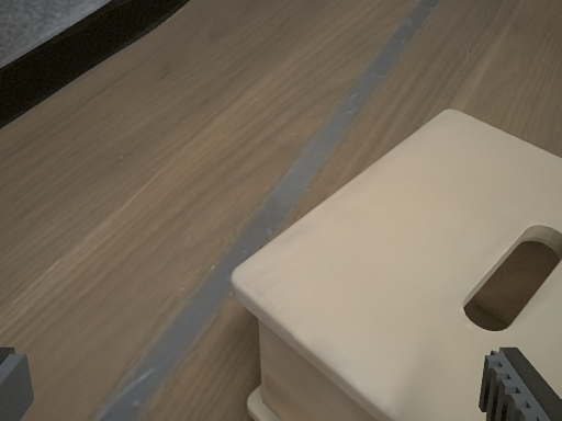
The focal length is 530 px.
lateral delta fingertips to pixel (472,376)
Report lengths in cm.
To line the gripper up with pixel (472,376), it needs to move 6.4 cm right.
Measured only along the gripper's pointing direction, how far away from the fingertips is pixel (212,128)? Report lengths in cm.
In the gripper's forward direction, the gap from the tips to pixel (212,128) measures 34.3 cm.
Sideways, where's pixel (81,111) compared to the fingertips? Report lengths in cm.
The left/right displacement of pixel (81,111) relative to the tool tip is 16.5 cm left.
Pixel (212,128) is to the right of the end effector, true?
no
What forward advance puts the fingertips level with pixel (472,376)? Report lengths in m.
The forward offset of pixel (472,376) from the gripper's fingertips along the gripper's pointing direction is 0.047 m.
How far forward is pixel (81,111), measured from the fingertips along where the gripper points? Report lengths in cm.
Along where the gripper points, the separation between its tips and pixel (81,111) is 36.4 cm.
